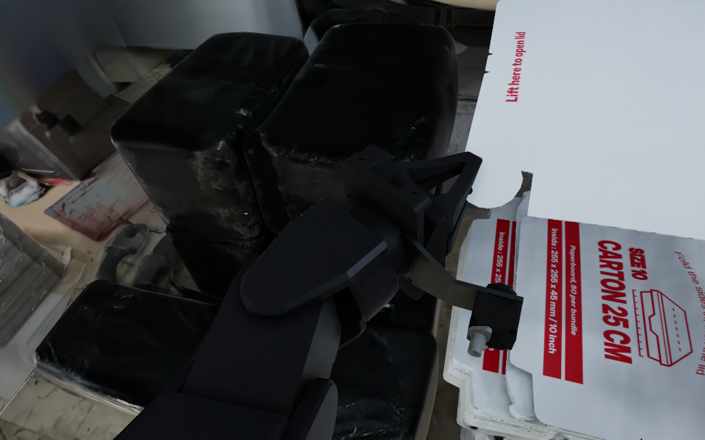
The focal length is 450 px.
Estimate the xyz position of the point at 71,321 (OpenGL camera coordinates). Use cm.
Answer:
(-64.6, -23.4, -103.7)

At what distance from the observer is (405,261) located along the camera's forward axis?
0.932ft

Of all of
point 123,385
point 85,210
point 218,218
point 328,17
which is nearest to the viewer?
point 218,218

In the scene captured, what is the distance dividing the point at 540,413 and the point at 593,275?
0.207 metres

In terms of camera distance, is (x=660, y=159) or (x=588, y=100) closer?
(x=660, y=159)

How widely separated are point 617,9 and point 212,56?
696 mm

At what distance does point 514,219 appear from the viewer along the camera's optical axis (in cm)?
72.0

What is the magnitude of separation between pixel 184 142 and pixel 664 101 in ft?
2.003

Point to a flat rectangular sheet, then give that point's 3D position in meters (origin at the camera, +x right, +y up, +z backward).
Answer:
(111, 182), at (-0.920, 0.143, -1.716)

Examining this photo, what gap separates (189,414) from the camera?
0.196m

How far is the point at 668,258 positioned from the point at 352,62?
54.7 centimetres

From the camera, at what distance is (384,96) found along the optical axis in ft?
2.225

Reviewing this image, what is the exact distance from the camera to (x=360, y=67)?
0.738 m

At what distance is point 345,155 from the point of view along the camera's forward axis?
24.17 inches

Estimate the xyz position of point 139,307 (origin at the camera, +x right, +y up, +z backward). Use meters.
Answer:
(-0.493, -0.203, -1.042)

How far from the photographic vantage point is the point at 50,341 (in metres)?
1.007

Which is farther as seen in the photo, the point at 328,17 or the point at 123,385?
the point at 328,17

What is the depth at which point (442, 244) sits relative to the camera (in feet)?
0.981
